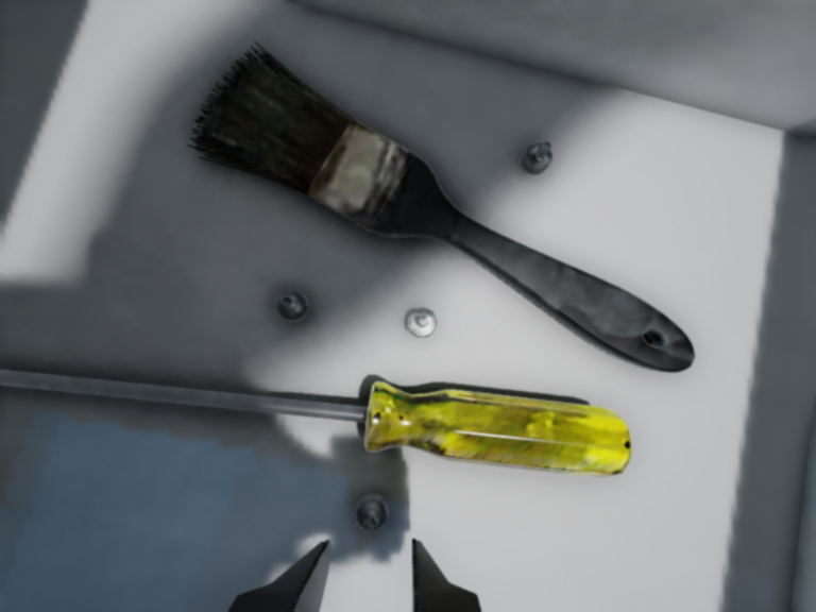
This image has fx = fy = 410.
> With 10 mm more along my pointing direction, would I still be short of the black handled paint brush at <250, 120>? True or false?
True.
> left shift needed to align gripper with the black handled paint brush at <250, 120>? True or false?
True.
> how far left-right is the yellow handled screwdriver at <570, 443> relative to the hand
Around 6.0 cm to the right.
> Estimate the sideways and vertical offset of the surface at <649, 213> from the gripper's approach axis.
It's 10.6 cm to the right and 10.7 cm up in the gripper's frame.
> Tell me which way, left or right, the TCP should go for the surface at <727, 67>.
That's right.
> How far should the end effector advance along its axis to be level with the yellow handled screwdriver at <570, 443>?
Approximately 0.8 cm.
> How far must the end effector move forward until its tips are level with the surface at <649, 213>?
About 4.3 cm.
